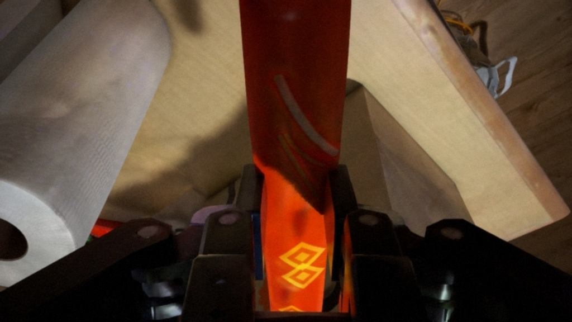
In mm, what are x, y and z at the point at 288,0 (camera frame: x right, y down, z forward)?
(1, -35, 100)

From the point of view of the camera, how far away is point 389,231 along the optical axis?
0.10 meters

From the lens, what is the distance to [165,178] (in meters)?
0.64

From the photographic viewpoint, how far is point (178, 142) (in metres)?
0.59

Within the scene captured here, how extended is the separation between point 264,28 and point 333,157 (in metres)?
0.05

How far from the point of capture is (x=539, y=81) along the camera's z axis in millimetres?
1385

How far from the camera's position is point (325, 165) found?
140mm

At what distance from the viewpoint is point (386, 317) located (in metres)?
0.07

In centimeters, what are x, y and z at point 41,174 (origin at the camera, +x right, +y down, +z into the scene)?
(-14.6, 0.8, 26.9)

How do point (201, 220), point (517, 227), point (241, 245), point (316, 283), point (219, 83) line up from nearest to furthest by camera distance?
point (241, 245) → point (201, 220) → point (316, 283) → point (219, 83) → point (517, 227)

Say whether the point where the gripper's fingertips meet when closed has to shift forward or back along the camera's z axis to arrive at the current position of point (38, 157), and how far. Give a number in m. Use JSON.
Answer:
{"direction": "forward", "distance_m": 0.118}

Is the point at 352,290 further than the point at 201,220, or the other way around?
the point at 201,220

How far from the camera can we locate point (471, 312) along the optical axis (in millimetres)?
111

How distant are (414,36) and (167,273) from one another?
0.45m

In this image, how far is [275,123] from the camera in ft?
0.41

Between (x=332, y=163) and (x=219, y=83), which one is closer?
(x=332, y=163)

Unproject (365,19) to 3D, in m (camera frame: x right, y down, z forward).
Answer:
(0.084, -0.149, 0.477)

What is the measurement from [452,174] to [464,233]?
0.55 m

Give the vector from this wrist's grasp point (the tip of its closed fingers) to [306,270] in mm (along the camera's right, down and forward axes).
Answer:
(5, 34, 27)

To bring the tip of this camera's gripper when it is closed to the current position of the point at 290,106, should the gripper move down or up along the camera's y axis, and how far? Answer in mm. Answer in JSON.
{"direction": "up", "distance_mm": 25}

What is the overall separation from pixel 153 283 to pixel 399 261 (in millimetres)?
56

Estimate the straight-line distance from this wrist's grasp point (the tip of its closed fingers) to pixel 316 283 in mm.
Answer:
57

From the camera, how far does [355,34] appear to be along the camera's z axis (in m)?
0.49

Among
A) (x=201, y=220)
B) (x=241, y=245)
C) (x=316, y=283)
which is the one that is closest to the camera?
(x=241, y=245)

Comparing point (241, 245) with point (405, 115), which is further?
point (405, 115)

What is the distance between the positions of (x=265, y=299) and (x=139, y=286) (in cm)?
33.6

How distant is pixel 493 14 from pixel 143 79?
1146 mm
